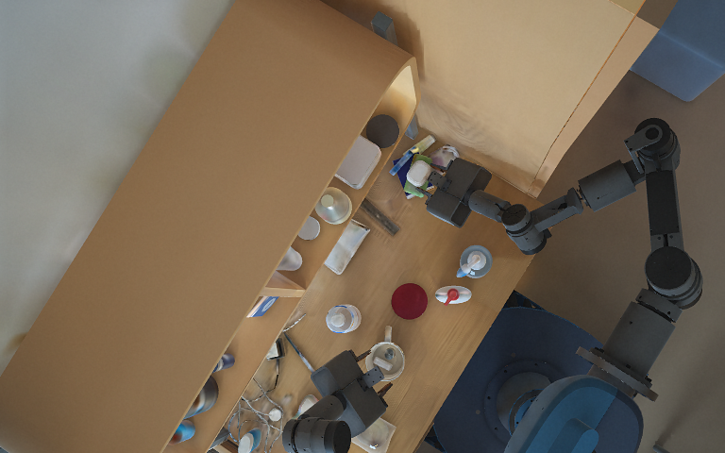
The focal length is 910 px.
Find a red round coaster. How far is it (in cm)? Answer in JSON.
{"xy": [409, 302], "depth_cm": 210.8}
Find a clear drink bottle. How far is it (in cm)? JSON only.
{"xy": [350, 320], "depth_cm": 195.1}
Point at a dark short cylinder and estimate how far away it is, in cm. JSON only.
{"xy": [386, 126], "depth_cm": 161.3}
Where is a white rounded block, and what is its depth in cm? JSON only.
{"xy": [421, 174], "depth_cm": 206.6}
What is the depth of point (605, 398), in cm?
161.6
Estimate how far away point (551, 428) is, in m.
1.622
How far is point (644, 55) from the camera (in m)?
2.651
